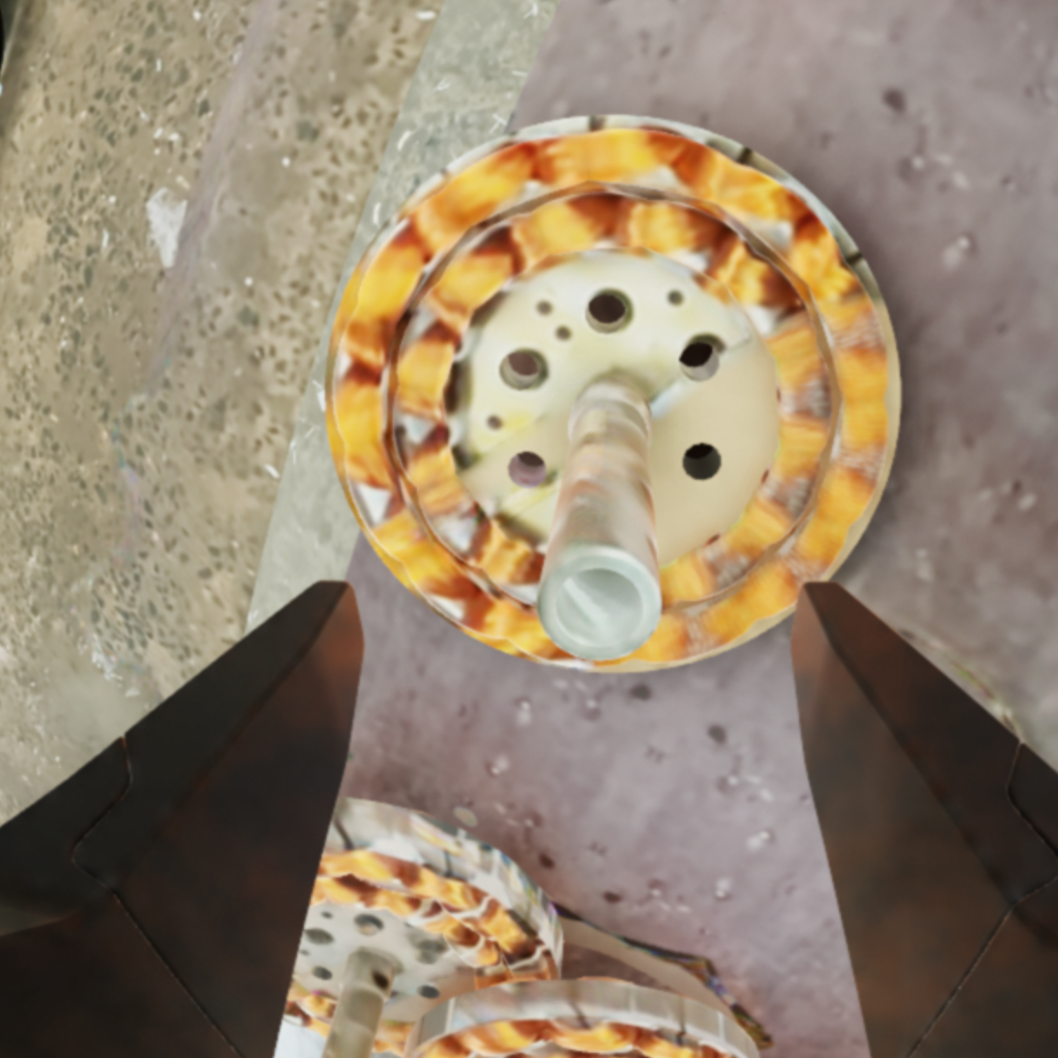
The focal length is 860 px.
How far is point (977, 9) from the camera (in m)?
0.160
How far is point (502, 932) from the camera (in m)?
0.231
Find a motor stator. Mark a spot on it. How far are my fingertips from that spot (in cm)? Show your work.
Where the fingertips would meet: at (575, 619), depth ≈ 10.0 cm
Motor stator: at (523, 581), depth ≈ 18.8 cm
Ahead = object depth - fingertip depth = 18.8 - 10.0 = 8.8 cm
Right of the fingertips ≈ -1.4 cm
Down from the fingertips ≈ 0.1 cm
Distance = √(ahead² + right² + down²) = √(8.8² + (-1.4)² + 0.1²) = 8.9 cm
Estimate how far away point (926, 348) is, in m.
0.188
